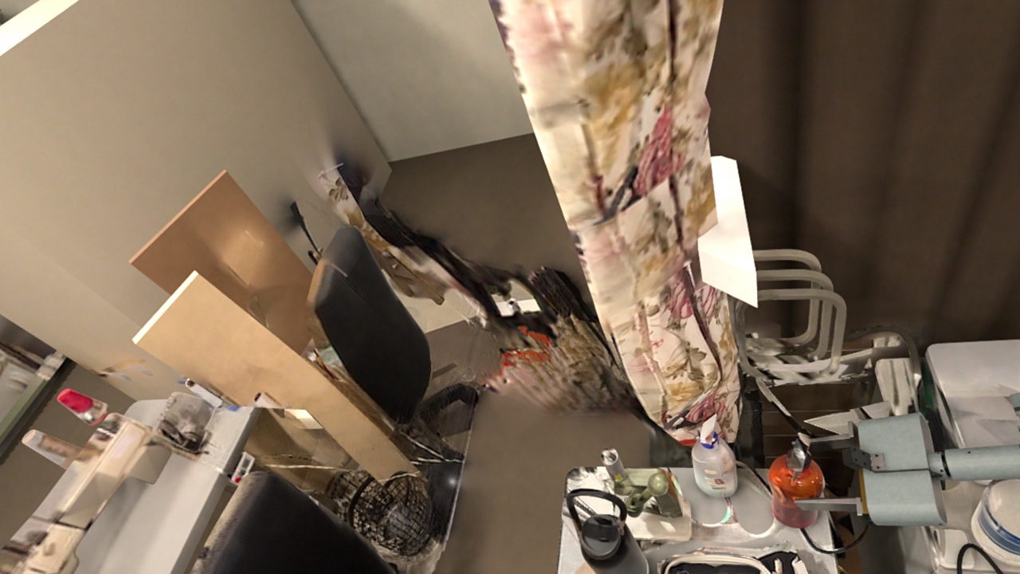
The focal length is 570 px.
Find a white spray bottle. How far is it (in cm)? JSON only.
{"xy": [710, 472], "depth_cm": 100.3}
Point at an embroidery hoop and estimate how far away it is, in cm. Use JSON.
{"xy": [741, 559], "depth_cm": 93.6}
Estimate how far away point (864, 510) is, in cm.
80.6
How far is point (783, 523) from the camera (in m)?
1.002
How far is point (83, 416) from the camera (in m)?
1.650
